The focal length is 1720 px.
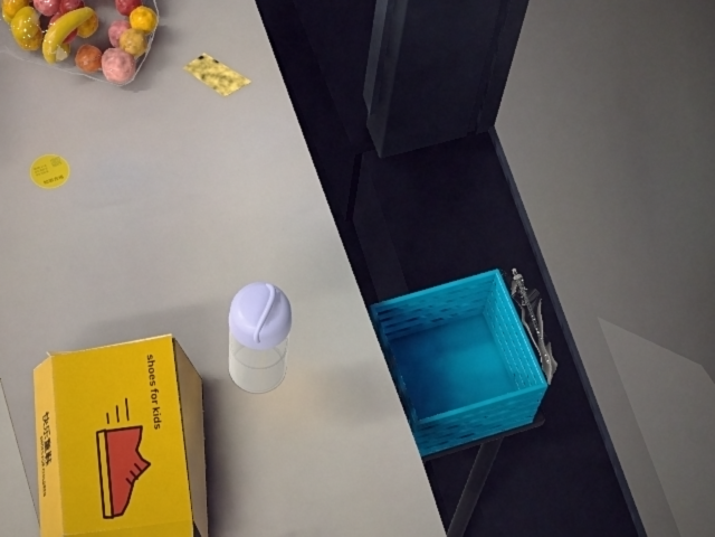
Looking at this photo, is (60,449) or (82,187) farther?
(82,187)

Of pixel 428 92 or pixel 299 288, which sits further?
pixel 428 92

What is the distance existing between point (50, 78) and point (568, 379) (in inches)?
35.79

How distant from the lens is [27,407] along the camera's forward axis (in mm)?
1812

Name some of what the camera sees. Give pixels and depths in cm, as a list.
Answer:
- yellow black box (125, 413): 173.0 cm
- teal crate (468, 330): 206.4 cm
- clear water bottle (258, 376): 179.2 cm

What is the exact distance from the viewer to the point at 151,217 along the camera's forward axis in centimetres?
192.6

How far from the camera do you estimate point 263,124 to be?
1993 millimetres

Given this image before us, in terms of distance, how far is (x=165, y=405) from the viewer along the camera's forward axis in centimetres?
173.8

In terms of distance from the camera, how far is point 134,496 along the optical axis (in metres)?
1.69

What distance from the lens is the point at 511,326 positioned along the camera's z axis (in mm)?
1980

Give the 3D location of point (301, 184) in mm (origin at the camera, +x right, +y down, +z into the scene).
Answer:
(-64, -96, 1961)

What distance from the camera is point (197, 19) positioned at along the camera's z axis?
205.3cm

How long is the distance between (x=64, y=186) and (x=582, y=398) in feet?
2.94

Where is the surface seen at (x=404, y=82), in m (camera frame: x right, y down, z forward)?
(0.068, -0.266, 2.455)

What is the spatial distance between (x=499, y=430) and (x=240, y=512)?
0.37 meters

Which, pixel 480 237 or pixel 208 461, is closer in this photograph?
pixel 208 461

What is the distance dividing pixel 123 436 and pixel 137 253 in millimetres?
263

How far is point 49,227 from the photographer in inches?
75.23
